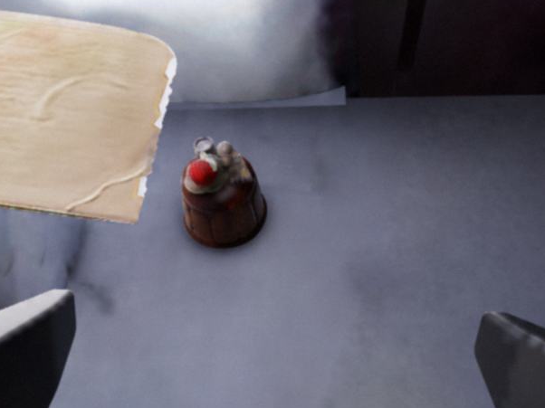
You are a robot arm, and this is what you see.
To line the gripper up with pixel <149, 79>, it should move 2 inches left and 2 inches up.
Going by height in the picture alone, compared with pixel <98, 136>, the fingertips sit lower.
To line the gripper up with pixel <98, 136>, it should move 3 inches left and 1 inch up.
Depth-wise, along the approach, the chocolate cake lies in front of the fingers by 9 inches.
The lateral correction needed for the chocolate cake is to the left.
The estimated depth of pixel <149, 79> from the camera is 11 inches.
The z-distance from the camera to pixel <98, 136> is 10 inches.
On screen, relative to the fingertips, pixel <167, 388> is lower.
